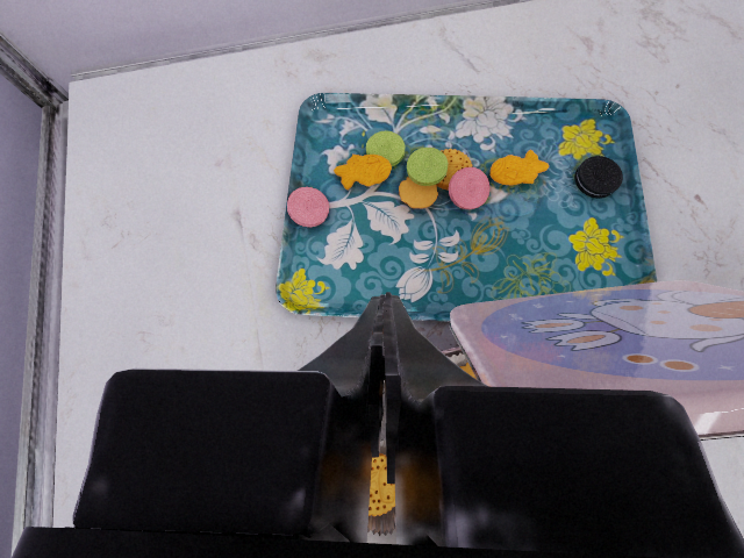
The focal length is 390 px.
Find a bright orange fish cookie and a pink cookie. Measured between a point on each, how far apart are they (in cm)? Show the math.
Bright orange fish cookie: at (378, 167), depth: about 42.9 cm
Pink cookie: at (474, 183), depth: about 42.1 cm
Difference across the image: about 10.5 cm
Depth difference = 42.9 - 42.1 = 0.8 cm
Distance = sqrt(difference across the image^2 + depth difference^2) = sqrt(10.5^2 + 0.8^2) = 10.5 cm
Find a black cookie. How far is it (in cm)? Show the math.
Pixel: (594, 172)
Opposite edges: (583, 192), (614, 161)
Size in the image = sqrt((614 - 583)^2 + (192 - 161)^2) = 44 px
Physical size: about 4.8 cm
Depth = focal length * physical size / size in the image = 390 * 4.8 / 44 = 42.5 cm
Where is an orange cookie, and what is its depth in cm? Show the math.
Pixel: (412, 193)
Opposite edges: (398, 189), (435, 200)
Size in the image = sqrt((435 - 398)^2 + (200 - 189)^2) = 39 px
Physical size: about 4.2 cm
Depth = focal length * physical size / size in the image = 390 * 4.2 / 39 = 42.0 cm
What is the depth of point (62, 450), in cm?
37.5
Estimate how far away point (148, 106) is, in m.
0.488
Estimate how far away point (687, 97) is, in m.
0.470
